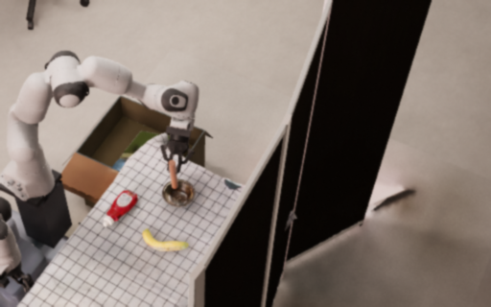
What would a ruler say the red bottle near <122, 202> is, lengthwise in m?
0.14 metres
